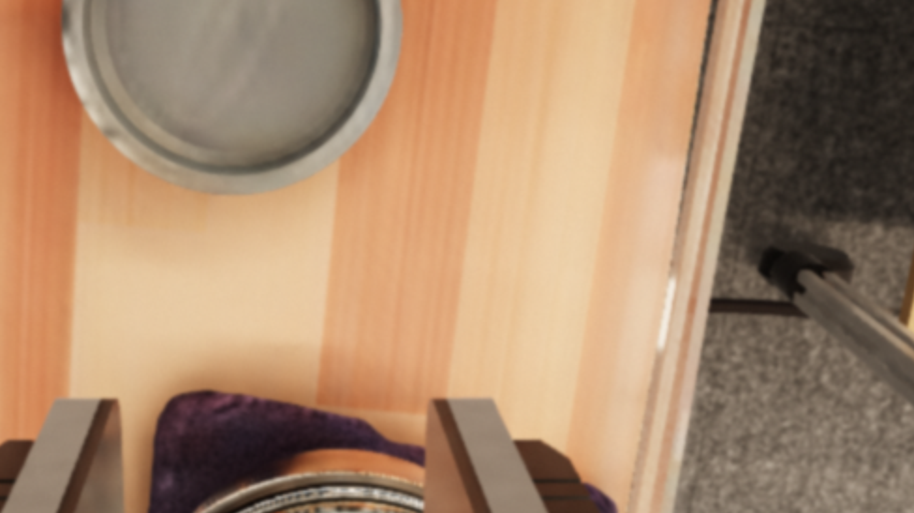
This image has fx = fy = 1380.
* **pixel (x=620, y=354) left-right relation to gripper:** right
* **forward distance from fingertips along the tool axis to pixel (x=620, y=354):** 6.4in
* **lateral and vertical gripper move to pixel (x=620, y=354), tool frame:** right: 3.2in; down: 1.5in
